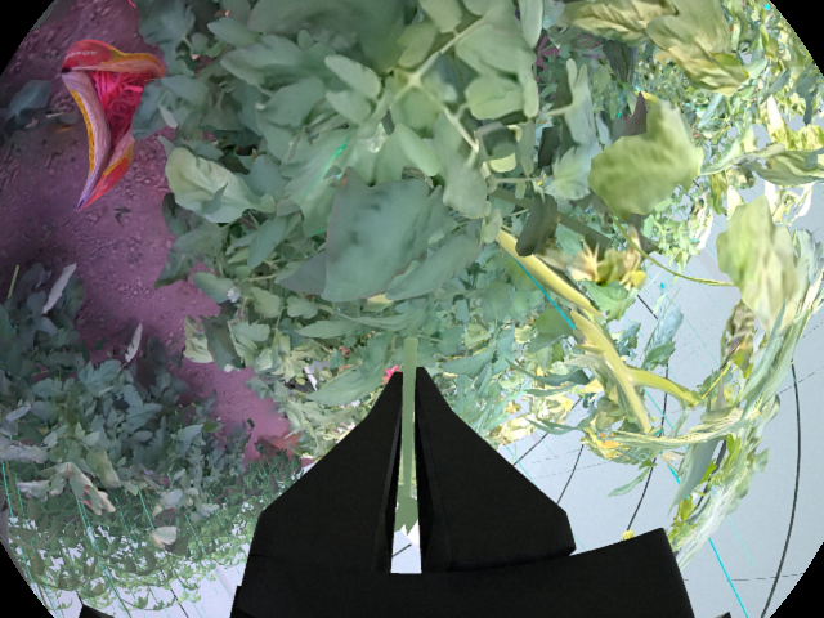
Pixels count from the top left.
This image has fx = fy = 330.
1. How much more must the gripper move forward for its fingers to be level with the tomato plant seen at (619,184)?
60 millimeters
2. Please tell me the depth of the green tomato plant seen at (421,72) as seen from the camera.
195 millimeters
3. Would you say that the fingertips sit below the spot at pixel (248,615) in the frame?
no
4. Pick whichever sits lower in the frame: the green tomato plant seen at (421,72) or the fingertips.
the fingertips
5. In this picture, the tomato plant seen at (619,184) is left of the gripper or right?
right
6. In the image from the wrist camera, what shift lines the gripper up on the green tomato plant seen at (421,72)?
9 millimeters to the right and 130 millimeters up
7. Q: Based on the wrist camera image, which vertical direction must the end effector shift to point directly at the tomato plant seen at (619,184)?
up
